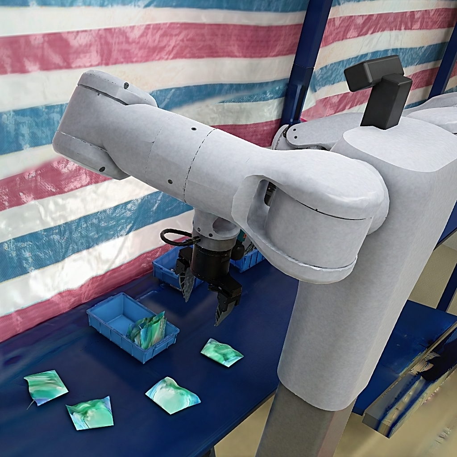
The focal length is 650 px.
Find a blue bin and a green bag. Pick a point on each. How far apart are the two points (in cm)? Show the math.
Blue bin: at (112, 312), depth ≈ 124.3 cm
Green bag: at (223, 357), depth ≈ 120.9 cm
Difference across the image ≈ 22.8 cm
Depth difference = 124.3 - 120.9 = 3.4 cm
Straight-line distance = √(difference across the image² + depth difference²) = √(22.8² + 3.4²) = 23.1 cm
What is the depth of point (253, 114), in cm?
152.1
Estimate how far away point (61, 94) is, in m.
1.076
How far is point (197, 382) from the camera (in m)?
1.154
